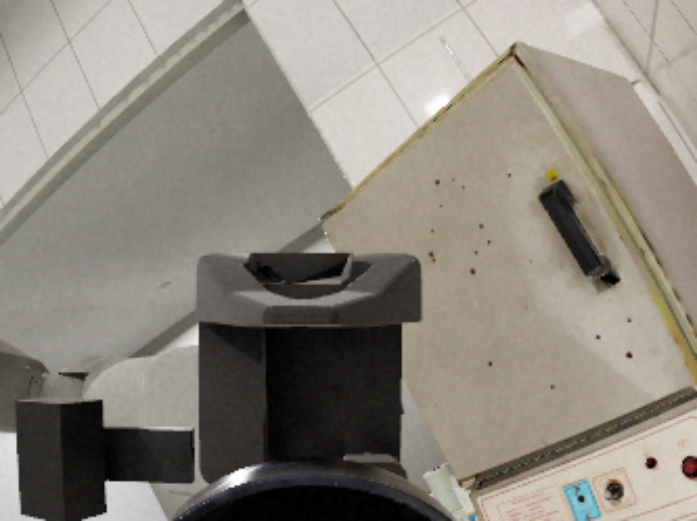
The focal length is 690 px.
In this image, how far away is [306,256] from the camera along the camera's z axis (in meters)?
0.205

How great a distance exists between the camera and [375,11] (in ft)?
4.371

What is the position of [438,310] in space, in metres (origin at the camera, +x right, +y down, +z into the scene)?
(0.103, 0.057, 0.776)

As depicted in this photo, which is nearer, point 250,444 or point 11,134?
point 250,444

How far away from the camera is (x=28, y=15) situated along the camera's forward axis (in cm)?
170.8

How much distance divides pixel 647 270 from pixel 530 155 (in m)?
0.163

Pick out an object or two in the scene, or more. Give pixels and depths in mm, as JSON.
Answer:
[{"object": "oven door", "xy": [536, 254], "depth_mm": 685}]

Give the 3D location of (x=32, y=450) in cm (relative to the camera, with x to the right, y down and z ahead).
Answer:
(-11.1, 6.4, 21.4)

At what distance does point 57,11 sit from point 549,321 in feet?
5.167

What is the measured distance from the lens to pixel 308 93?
1.378 m

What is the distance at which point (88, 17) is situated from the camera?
1617mm

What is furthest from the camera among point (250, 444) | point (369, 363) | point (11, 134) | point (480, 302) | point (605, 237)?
point (11, 134)

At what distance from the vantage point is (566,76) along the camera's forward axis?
0.745m

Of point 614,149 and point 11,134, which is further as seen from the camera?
point 11,134

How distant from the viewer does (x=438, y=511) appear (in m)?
0.094

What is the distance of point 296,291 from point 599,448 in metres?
0.582

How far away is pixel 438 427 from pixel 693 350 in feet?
1.049

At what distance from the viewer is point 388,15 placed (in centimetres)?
132.2
